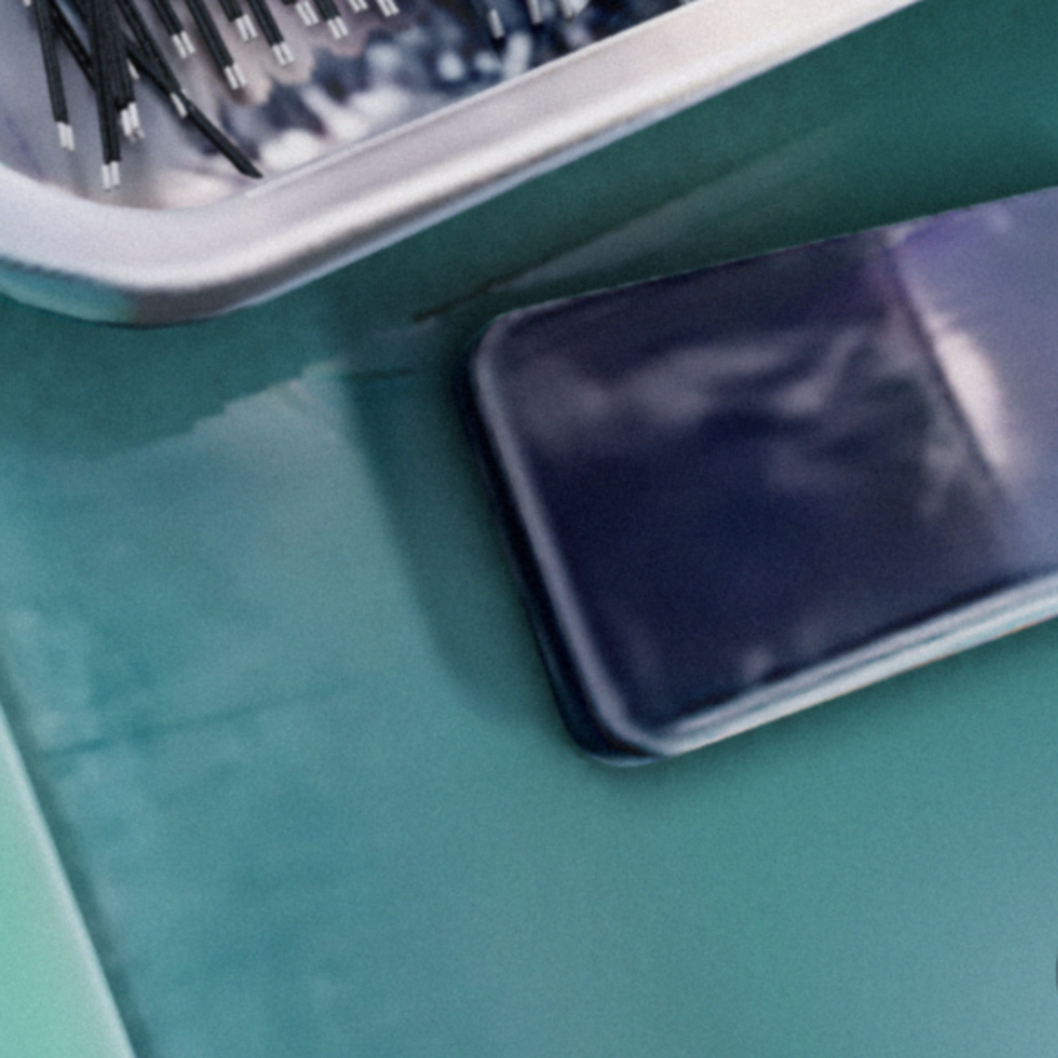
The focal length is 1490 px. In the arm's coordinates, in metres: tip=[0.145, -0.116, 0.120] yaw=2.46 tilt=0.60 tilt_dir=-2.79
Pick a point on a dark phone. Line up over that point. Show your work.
Dark phone: at (1029, 349)
Going straight down, the gripper lands at: (75, 901)
Offset right in the image ≈ 0.162 m
Offset up in the image ≈ 0.097 m
Image right, in the arm's axes = (cos(yaw), sin(yaw)) = (cos(2.46), sin(2.46)) = (-0.777, 0.630)
Image up, in the arm's axes = (-sin(yaw), cos(yaw)) = (-0.630, -0.777)
Move = offset right * image right + offset up * image up = 0.162 * (-0.777, 0.630) + 0.097 * (-0.630, -0.777) = (-0.187, 0.027) m
Target = tip + move = (0.145, -0.116) + (-0.187, 0.027) = (-0.042, -0.089) m
Distance to move = sqrt((-0.187)^2 + 0.027^2) = 0.189 m
Lined up already (within 0.02 m)? 0.189 >= 0.02, so no
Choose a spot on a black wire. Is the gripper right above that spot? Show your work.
Black wire: at (109, 135)
Going straight down, the gripper lands at: (75, 901)
Offset right in the image ≈ -0.001 m
Offset up in the image ≈ 0.101 m
Image right, in the arm's axes = (cos(yaw), sin(yaw)) = (cos(2.46), sin(2.46)) = (-0.777, 0.630)
Image up, in the arm's axes = (-sin(yaw), cos(yaw)) = (-0.630, -0.777)
Move = offset right * image right + offset up * image up = -0.001 * (-0.777, 0.630) + 0.101 * (-0.630, -0.777) = (-0.063, -0.079) m
Target = tip + move = (0.145, -0.116) + (-0.063, -0.079) = (0.082, -0.195) m
Distance to move = sqrt((-0.063)^2 + (-0.079)^2) = 0.101 m
Lined up (within 0.02 m)? 0.101 >= 0.02, so no
